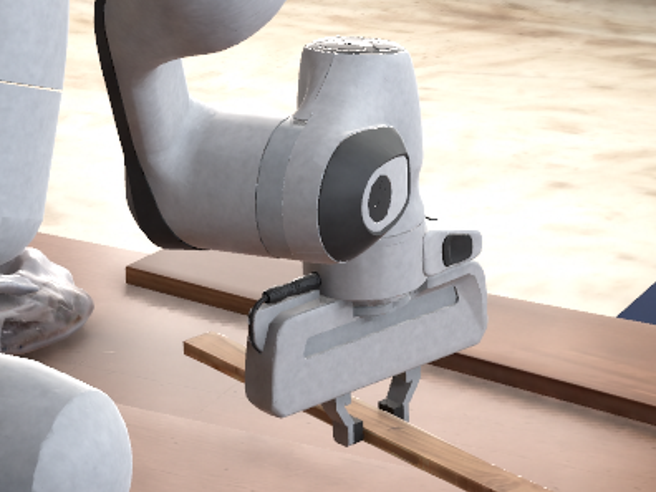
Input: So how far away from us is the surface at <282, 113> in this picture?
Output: 3.34 metres.
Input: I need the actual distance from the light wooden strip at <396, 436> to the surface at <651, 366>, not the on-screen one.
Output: 0.43 metres.
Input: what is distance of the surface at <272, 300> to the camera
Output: 1.90 metres.
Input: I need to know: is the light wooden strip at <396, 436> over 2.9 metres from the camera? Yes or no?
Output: No.
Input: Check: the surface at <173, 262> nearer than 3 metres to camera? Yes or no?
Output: Yes.
